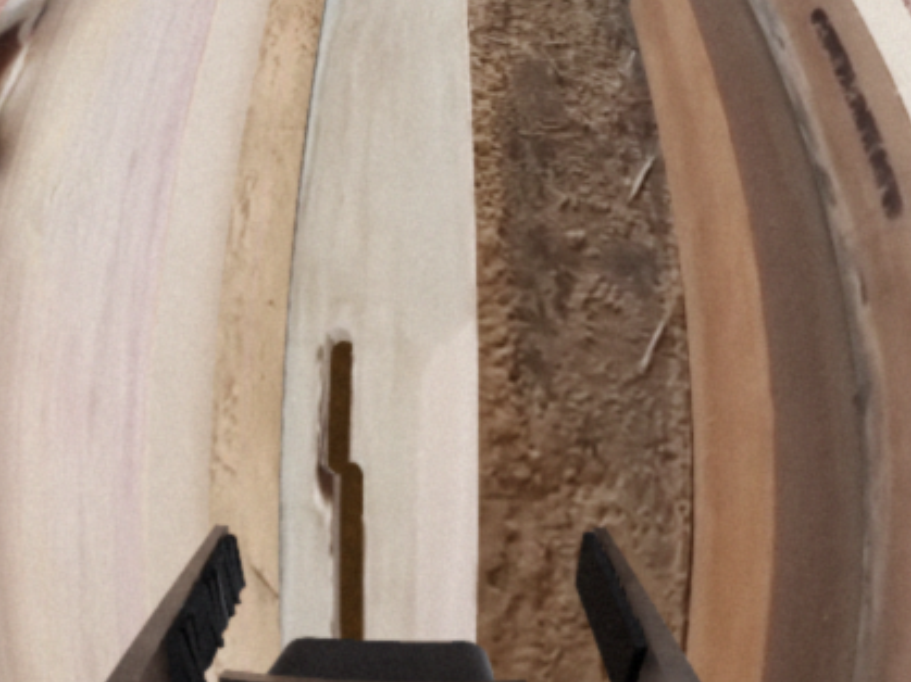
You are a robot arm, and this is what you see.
1. Sighting down the gripper, is the point at <320, 554> within 2.1 centimetres of that line? (Y/N)
N
2. Which way, and how far, should the hand shift sideways to be centered on the point at <759, 190>? Measure in cm. Spell it out.
Right: seventeen centimetres
3. How far off are the gripper fingertips from the point at <261, 22>? Measure in cm. Spell it out.
Thirty-five centimetres
4. What forward advance puts the fingertips level with the point at <320, 554>? Measure in cm. Spell it out.
Four centimetres
5. Relative to the claw's center line in the wrist camera, how far up or down is the point at <759, 190>? Measure in cm. Spell it out.
Up: eleven centimetres
